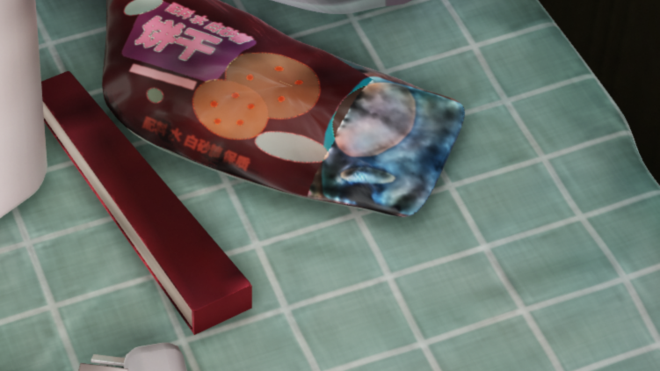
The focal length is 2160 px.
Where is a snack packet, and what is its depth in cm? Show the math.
Position in the image: (295, 92)
Endpoints: (105, 39), (437, 179)
Apparent size = √((437 - 105)² + (179 - 39)²) = 360 px
Real size ≈ 17.2 cm
Distance from the camera = focal length × real size / apparent size = 2160 × 17.2 / 360 = 103.2 cm
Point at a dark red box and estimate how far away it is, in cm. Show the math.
Position in the image: (175, 250)
Endpoints: (112, 218), (164, 182)
Apparent size = √((164 - 112)² + (218 - 182)²) = 63 px
Real size ≈ 3.0 cm
Distance from the camera = focal length × real size / apparent size = 2160 × 3.0 / 63 = 102.9 cm
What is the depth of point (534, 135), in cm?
102.1
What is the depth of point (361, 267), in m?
0.972
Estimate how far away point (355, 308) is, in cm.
95.7
